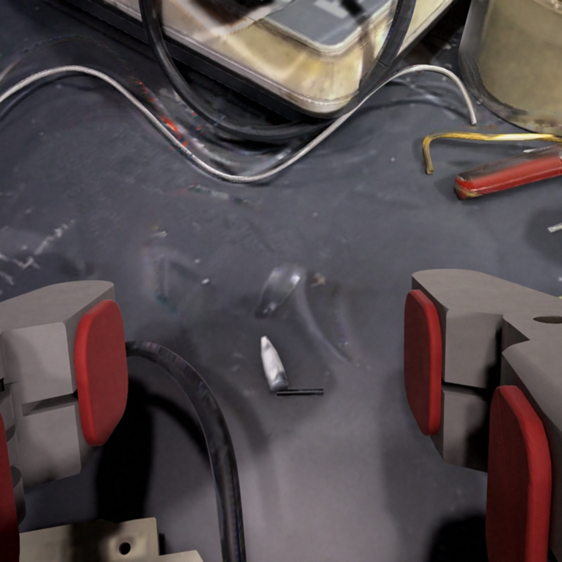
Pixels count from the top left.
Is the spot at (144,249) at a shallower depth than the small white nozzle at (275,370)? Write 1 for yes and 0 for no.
0
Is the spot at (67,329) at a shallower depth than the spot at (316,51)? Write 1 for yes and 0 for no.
1
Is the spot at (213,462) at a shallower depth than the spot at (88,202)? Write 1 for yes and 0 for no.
1
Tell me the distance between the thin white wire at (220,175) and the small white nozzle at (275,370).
0.098 meters
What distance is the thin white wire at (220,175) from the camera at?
0.262 meters
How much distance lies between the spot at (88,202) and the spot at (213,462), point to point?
0.156 meters
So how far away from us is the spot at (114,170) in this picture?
0.269 meters
